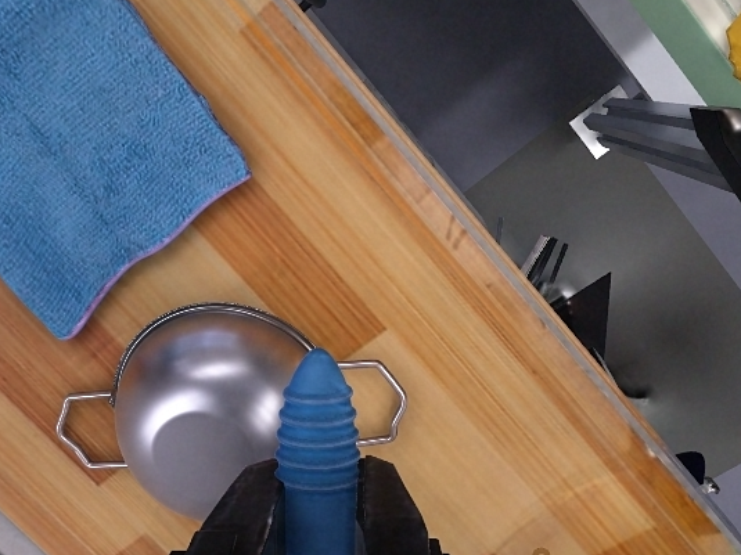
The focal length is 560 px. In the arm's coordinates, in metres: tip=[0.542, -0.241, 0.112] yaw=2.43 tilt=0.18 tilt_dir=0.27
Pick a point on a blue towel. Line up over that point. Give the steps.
Blue towel: pixel (42, 60)
Going straight down, the gripper lands at: (346, 372)
Error right in the image ~ -0.105 m
Error up in the image ~ 0.117 m
Image right, in the arm's axes = (cos(yaw), sin(yaw)) = (cos(2.43), sin(2.43)) = (-0.757, 0.653)
Image up, in the arm's axes = (-sin(yaw), cos(yaw)) = (-0.653, -0.757)
Move = error right * image right + error up * image up = -0.105 * (-0.757, 0.653) + 0.117 * (-0.653, -0.757) = (0.003, -0.157) m
New position = tip + move = (0.542, -0.241) + (0.003, -0.157) = (0.545, -0.398) m
Distance to move = sqrt(0.003**2 + (-0.157)**2) = 0.157 m
Lined up already (within 0.02 m)? 0.157 >= 0.02, so no
